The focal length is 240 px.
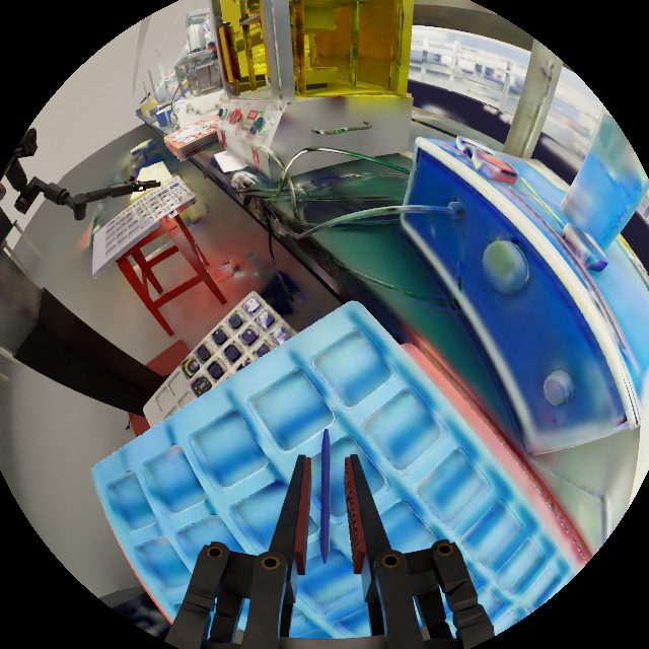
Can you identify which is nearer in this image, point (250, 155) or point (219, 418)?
point (219, 418)

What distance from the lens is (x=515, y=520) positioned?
12.3 centimetres

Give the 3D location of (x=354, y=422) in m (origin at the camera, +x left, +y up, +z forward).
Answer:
(-0.023, -0.075, 0.177)

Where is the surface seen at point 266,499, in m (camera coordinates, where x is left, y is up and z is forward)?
(0.046, -0.138, 0.156)

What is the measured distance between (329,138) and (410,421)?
454 millimetres

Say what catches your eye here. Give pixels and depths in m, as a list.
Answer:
- light grey tray [169, 401]: 0.544 m
- red stool [174, 231]: 0.789 m
- bent hose [291, 161]: 0.297 m
- small red block [483, 160]: 0.146 m
- white paper [230, 164]: 0.442 m

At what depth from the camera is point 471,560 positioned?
0.354 feet

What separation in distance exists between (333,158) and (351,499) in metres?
0.50

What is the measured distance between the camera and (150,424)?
0.50m

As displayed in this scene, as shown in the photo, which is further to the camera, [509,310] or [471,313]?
[471,313]

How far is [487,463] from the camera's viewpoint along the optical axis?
0.15 meters

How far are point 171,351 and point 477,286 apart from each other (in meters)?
1.25

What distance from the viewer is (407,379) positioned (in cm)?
19.3

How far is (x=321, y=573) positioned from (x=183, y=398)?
558mm

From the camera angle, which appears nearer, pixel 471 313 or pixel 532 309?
pixel 532 309

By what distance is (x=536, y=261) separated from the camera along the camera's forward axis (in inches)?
5.02

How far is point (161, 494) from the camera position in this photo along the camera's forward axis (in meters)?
0.15

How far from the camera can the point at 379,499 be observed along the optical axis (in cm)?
14.6
